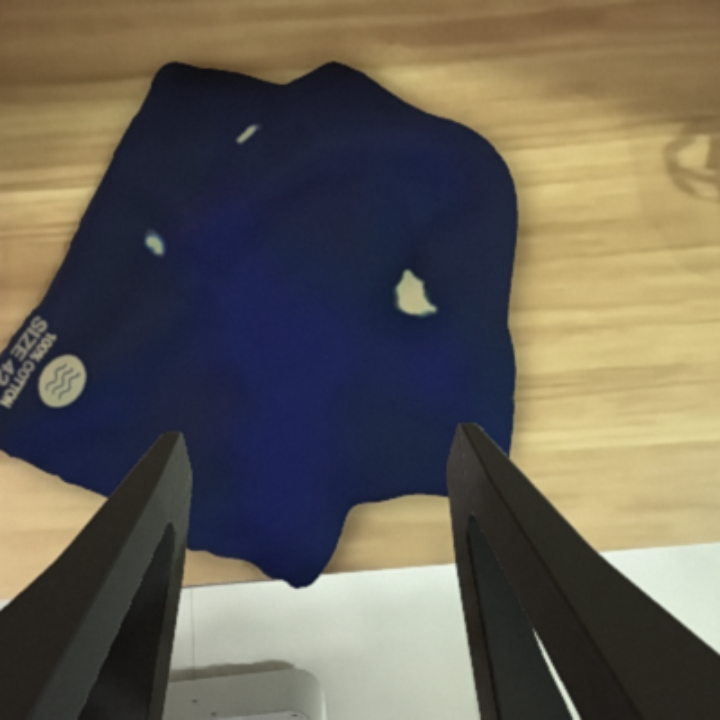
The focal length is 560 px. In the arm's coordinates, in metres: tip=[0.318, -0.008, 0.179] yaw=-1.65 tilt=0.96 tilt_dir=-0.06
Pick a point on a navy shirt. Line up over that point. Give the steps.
Navy shirt: at (179, 294)
Spot straight below the gripper: (327, 468)
Error right in the image: about -0.084 m
Error up in the image: about 0.098 m
Image right, in the arm's axes = (cos(yaw), sin(yaw)) = (cos(-1.65), sin(-1.65)) = (-0.079, -0.997)
Image up, in the arm's axes = (-sin(yaw), cos(yaw)) = (0.997, -0.079)
Move = error right * image right + error up * image up = -0.084 * (-0.079, -0.997) + 0.098 * (0.997, -0.079) = (0.104, 0.076) m
New position = tip + move = (0.318, -0.008) + (0.104, 0.076) = (0.422, 0.068) m
Length of the move = sqrt(0.104^2 + 0.076^2) = 0.129 m
Lined up before the move (within 0.02 m)? 0.129 >= 0.02, so no
